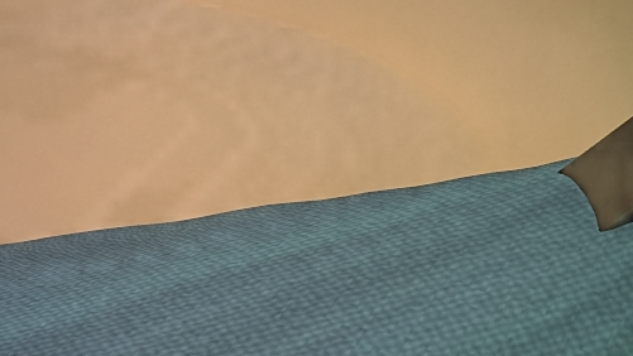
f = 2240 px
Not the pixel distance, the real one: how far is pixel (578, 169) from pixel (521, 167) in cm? Just about 40.6 cm.
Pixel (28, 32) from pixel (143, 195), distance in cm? The distance is about 11.2 cm.
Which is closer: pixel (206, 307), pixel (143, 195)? It's pixel (206, 307).
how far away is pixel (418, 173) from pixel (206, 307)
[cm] Close to 41.7 cm.
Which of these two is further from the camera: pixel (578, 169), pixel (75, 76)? It would be pixel (75, 76).
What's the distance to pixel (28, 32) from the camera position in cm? Approximately 82.3 cm.
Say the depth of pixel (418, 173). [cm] Estimated at 73.6 cm.
